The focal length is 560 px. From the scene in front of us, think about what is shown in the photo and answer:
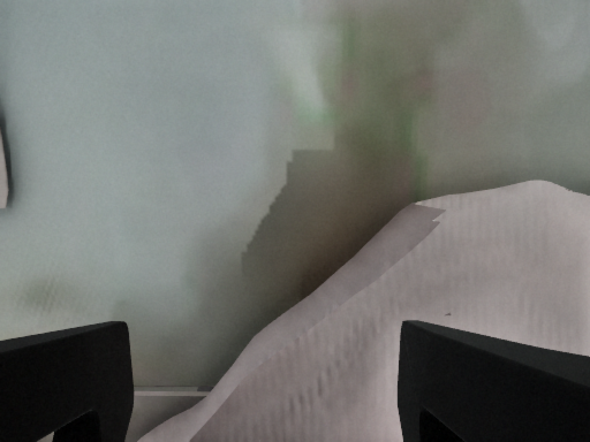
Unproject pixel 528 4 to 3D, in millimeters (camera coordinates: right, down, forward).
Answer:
(62, -58, 150)

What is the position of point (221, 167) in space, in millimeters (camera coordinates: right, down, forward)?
(-21, -15, 160)

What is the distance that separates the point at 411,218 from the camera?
14.3cm

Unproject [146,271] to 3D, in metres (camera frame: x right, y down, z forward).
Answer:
(-0.044, 0.015, 0.167)

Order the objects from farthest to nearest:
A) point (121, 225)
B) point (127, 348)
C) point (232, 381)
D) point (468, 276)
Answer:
point (121, 225), point (232, 381), point (468, 276), point (127, 348)

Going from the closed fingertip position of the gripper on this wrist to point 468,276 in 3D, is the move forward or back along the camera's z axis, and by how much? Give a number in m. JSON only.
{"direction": "forward", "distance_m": 0.035}

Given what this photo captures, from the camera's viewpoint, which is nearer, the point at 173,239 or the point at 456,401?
the point at 456,401

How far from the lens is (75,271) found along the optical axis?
16.7 centimetres

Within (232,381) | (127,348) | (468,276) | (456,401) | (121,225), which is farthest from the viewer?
(121,225)

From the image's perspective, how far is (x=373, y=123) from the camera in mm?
157

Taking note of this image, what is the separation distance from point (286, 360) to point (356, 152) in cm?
6.1

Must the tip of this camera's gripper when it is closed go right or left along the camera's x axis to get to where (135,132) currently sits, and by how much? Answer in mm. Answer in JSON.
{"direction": "left", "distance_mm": 40}

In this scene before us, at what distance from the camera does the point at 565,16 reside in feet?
0.49

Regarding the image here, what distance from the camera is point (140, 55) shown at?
0.498 feet

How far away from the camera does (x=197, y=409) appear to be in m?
0.17

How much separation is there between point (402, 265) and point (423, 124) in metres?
0.05

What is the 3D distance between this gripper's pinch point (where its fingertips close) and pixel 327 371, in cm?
5.3

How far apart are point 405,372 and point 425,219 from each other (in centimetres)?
5.6

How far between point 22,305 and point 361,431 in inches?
4.16

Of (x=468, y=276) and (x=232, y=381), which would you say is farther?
(x=232, y=381)

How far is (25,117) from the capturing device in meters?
0.15

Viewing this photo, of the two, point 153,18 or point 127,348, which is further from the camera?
point 153,18

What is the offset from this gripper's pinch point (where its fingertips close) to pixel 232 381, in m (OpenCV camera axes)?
(-0.011, 0.019, 0.055)

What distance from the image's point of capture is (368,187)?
0.531 ft

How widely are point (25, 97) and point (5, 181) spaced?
24 millimetres

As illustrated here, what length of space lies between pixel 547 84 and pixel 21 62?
0.14m

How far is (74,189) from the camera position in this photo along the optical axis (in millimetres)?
161
